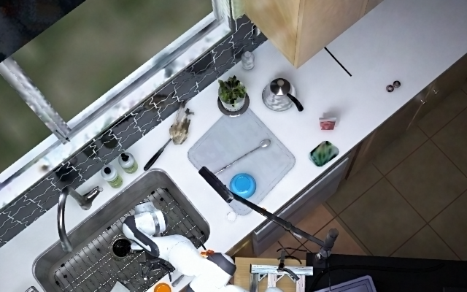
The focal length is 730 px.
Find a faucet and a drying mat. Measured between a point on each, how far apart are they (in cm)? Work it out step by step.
Faucet: at (87, 200), depth ≈ 313.0 cm
Drying mat: at (220, 138), depth ≈ 325.6 cm
Gap in the image plane ≈ 62.8 cm
Depth gap = 325.6 − 313.0 = 12.6 cm
Distance = √(gap in the image plane² + depth gap²) = √(62.8² + 12.6²) = 64.1 cm
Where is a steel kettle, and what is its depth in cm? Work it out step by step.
Location: (283, 90)
Opposite edges: (262, 94), (296, 94)
Size in the image = 296 − 262 = 34 px
Real size ≈ 15.7 cm
Depth = focal length × real size ÷ size in the image = 730 × 15.7 ÷ 34 = 337.1 cm
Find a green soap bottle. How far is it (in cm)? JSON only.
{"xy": [130, 163], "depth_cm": 311.8}
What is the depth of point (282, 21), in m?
2.639
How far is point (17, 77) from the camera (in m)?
2.328
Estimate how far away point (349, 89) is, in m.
3.303
